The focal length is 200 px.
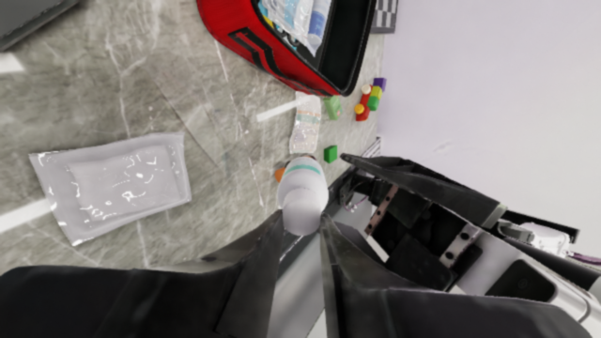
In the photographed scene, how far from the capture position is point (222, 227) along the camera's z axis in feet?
1.078

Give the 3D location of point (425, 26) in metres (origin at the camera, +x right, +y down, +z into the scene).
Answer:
(0.390, -0.443, 0.617)

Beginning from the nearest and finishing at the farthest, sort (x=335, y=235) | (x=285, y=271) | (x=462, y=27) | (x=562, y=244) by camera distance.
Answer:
(x=335, y=235) < (x=562, y=244) < (x=285, y=271) < (x=462, y=27)

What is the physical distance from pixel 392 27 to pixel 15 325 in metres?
0.821

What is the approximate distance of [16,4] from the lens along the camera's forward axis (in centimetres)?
12.9

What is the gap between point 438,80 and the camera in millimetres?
658

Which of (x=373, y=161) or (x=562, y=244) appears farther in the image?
(x=562, y=244)

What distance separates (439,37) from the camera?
23.90 inches

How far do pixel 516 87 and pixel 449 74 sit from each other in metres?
0.170

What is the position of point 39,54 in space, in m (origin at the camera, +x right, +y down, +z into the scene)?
(-0.204, -0.089, 0.155)

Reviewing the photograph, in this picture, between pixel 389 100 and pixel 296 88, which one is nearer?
pixel 296 88

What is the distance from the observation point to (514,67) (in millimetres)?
541

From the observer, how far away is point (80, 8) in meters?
0.164

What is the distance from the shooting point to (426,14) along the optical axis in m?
0.603

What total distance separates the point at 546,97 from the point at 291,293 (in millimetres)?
876

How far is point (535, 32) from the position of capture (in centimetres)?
49.4

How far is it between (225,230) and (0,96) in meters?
0.265
